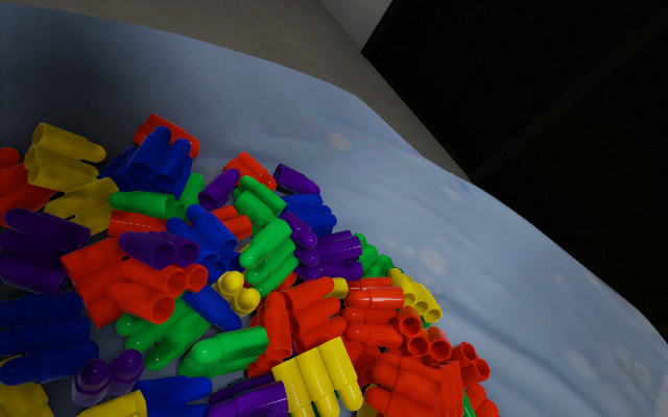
What is the distance between the camera and the yellow block at x=303, y=379? Tell me briefly.
Answer: 22.0cm.
Let me know the depth of the red block at x=392, y=372. Tell me briefly.
Answer: The red block at x=392, y=372 sits about 22.9cm away.
Please tell me the depth of point x=87, y=364 as seen from the camera. Tell me briefly.
Answer: It's about 17.3cm away.
When you look at this picture and think about how far things are from the camera, which would you say is nearer, point x=1, y=212 or point x=254, y=176? Tell me briefly.
Answer: That's point x=1, y=212.
How far does point x=262, y=292 lie from the point of view of this shot? Tell me briefly.
Answer: Its depth is about 25.2cm.
